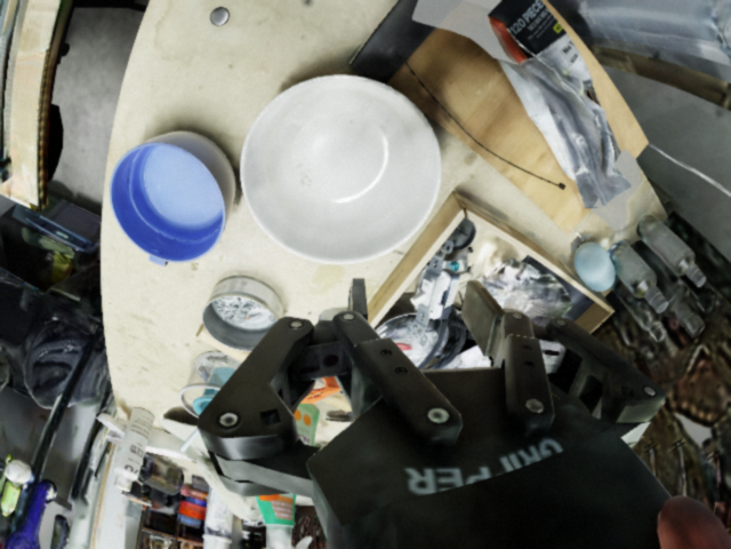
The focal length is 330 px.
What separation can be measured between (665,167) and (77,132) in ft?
5.99

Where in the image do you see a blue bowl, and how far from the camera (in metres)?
[186,172], 0.253 metres

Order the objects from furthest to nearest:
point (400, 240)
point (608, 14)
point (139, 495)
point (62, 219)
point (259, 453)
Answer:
point (62, 219)
point (139, 495)
point (608, 14)
point (400, 240)
point (259, 453)

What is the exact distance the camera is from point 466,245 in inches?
12.30

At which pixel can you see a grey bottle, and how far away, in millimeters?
[643, 279], 281 millimeters

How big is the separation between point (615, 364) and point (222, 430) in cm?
12.1

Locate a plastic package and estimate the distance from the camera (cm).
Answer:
(540, 88), 19.3 cm

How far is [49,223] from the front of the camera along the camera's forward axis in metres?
0.85

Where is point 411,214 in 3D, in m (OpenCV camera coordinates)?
(0.036, -0.047, 0.258)

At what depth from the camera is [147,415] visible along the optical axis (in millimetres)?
518

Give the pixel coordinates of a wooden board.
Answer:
(473, 71)

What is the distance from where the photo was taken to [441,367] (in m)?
0.35

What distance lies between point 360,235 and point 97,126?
1.39 m

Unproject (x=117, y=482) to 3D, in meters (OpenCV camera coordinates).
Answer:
(-0.441, 0.368, 0.396)

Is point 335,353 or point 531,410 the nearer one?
point 531,410

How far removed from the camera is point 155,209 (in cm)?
27.1

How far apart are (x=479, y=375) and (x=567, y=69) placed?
8.17 inches

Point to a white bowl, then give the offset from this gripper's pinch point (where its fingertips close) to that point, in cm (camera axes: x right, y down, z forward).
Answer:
(302,175), offset (-7.7, -9.2, 9.6)

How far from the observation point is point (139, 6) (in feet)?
2.14

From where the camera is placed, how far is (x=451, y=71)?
203 mm

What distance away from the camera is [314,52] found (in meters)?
0.21

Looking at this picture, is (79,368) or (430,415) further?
(79,368)
